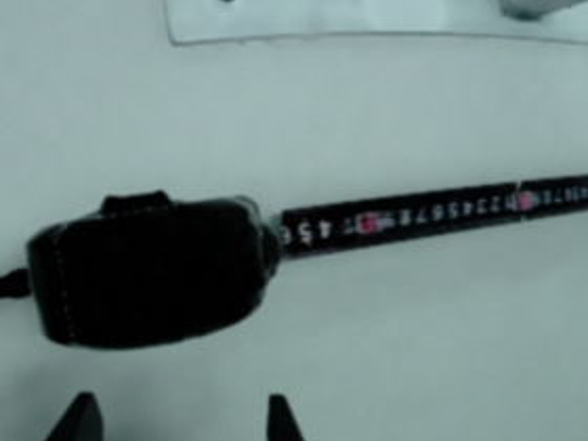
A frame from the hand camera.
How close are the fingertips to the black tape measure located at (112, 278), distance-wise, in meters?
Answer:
0.049 m.
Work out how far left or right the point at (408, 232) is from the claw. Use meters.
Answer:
Right: 0.095 m.
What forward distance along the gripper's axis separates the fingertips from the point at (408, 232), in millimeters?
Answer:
131 mm.
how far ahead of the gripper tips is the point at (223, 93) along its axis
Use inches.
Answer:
6.4 in.
